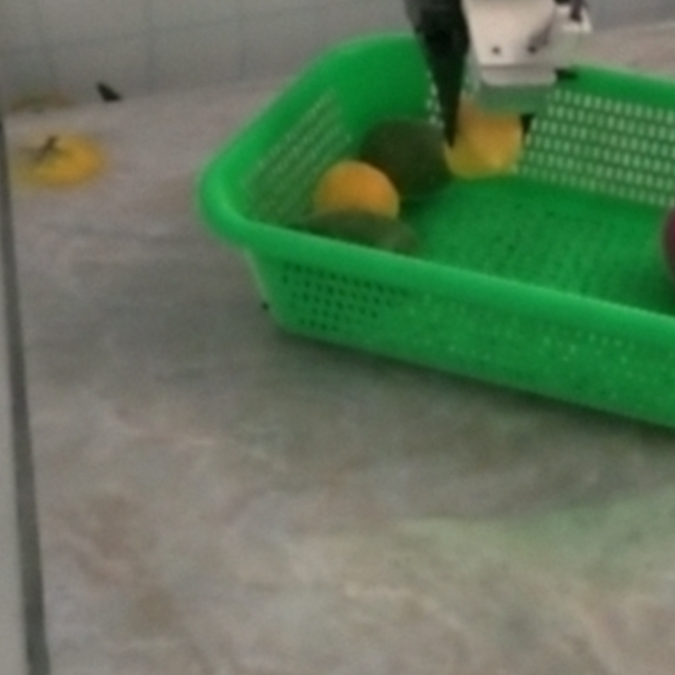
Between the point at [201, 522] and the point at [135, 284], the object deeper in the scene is the point at [135, 284].
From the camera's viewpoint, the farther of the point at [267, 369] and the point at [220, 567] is the point at [267, 369].
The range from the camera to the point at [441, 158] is 814 mm.
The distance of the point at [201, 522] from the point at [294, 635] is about 90 mm.
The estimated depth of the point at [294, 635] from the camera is 581 mm.
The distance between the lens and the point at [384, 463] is 662 mm.
